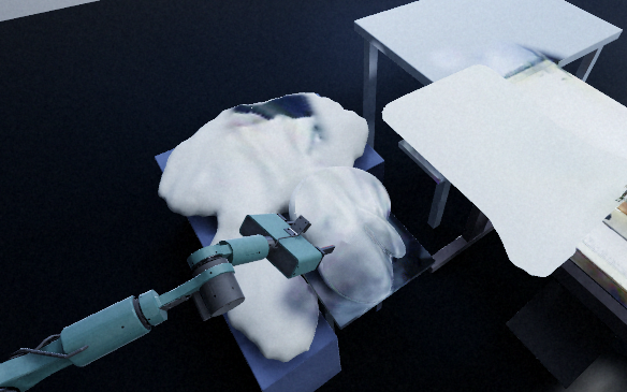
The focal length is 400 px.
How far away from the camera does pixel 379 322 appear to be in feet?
4.835

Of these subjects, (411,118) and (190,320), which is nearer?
(411,118)

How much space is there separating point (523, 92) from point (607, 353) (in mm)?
1011

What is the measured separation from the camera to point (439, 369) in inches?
52.90

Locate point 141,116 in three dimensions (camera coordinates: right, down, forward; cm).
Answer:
(-86.1, -42.9, 231.7)

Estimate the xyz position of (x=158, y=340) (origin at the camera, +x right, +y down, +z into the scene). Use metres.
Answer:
(-0.506, 0.496, 1.543)

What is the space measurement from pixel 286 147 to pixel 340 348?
728 mm

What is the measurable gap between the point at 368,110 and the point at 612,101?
95.2 cm

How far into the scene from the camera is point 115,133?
7.366ft

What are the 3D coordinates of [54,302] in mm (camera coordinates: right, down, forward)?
(-900, 377, 1685)

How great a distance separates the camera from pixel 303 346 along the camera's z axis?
1.085 meters

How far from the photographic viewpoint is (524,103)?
104.9 centimetres

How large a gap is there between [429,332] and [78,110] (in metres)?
2.117

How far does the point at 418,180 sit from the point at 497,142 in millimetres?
908

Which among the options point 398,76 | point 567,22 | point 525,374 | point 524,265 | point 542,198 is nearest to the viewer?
point 524,265

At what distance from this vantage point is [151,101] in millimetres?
2392

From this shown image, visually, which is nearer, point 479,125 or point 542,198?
point 542,198

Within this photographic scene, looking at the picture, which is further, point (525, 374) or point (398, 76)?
point (398, 76)

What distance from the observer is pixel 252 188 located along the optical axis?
1312mm

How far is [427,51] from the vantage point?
1310 millimetres

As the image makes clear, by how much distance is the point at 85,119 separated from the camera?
2.330m

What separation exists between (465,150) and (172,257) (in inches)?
49.91

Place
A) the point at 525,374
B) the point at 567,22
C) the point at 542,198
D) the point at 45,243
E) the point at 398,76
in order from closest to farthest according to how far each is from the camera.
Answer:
1. the point at 542,198
2. the point at 525,374
3. the point at 567,22
4. the point at 45,243
5. the point at 398,76
